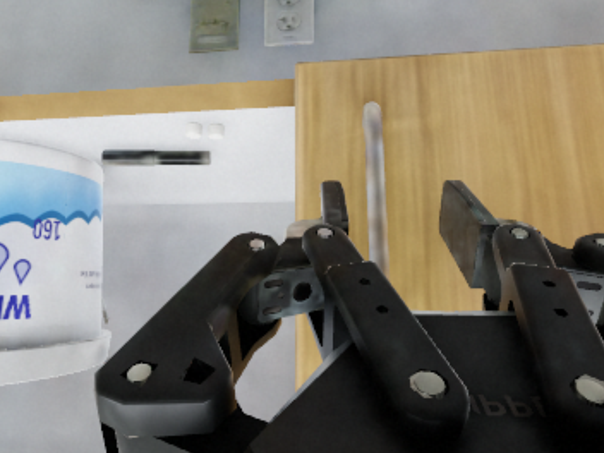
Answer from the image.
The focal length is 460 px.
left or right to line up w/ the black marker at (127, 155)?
left
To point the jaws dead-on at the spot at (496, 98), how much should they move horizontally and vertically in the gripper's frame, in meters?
right 0.062m, up 0.024m
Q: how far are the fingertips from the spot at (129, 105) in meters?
around 0.180m
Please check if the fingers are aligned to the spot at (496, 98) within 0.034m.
no
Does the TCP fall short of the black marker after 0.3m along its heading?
no
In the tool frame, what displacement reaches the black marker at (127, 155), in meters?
left 0.163m, down 0.042m, forward 0.160m
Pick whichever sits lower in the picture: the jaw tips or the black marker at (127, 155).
the jaw tips
